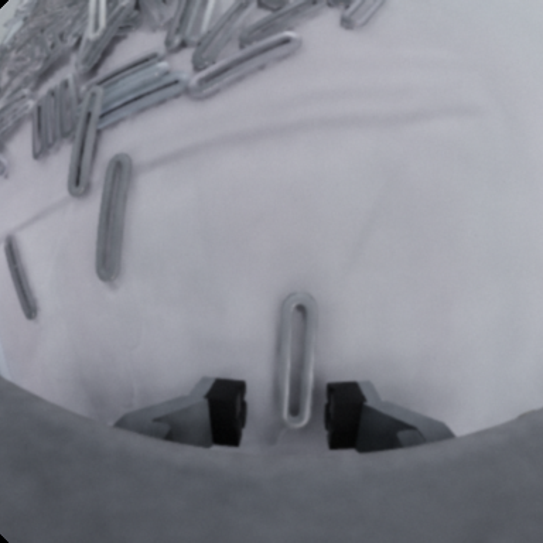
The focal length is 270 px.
**What's the grasp width for the grey oval link at x=300, y=297?**
1.4 centimeters.

**Find the depth of the grey oval link at x=300, y=297.**
9.7 centimeters.

